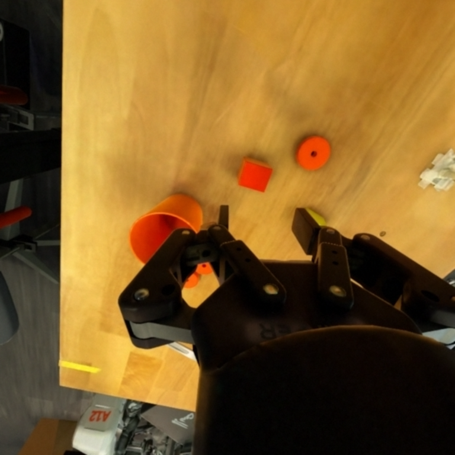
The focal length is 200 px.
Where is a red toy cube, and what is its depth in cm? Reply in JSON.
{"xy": [256, 176], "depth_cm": 22.8}
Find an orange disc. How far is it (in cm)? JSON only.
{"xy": [313, 163], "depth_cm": 24.2}
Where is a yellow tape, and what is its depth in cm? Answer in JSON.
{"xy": [89, 368], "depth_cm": 48.4}
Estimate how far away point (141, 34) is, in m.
0.197
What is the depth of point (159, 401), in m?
0.561
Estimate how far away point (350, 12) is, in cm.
18.7
